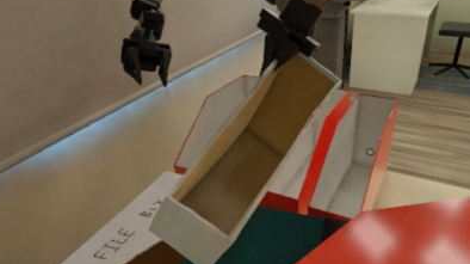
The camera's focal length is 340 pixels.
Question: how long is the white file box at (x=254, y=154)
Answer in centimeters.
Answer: 40.8 cm, roughly.

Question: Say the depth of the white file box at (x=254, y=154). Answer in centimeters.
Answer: Roughly 71.7 cm.

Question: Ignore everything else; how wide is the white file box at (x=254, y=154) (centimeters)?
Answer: About 10.9 cm across.

